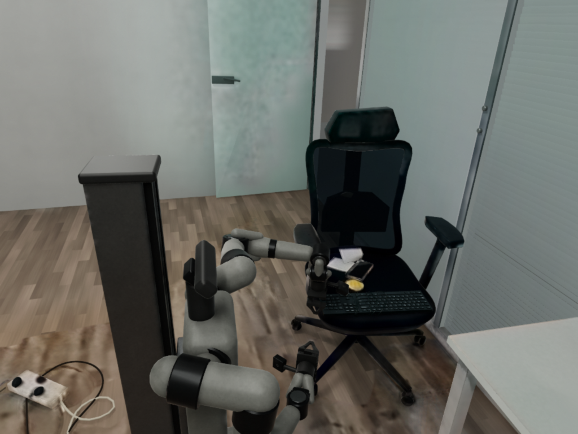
Question: Which of the spot at pixel [509, 366] and the black phone @ [363, 270] is the camera farther from?
Answer: The black phone @ [363, 270]

Question: depth of the black keyboard @ [401, 302]
Answer: 167 cm

Question: From where this photo was taken, how far away is the spot at pixel [443, 296]?
Answer: 207 cm

Question: What is the depth value of the white notebook @ [348, 259]?
Answer: 195 cm

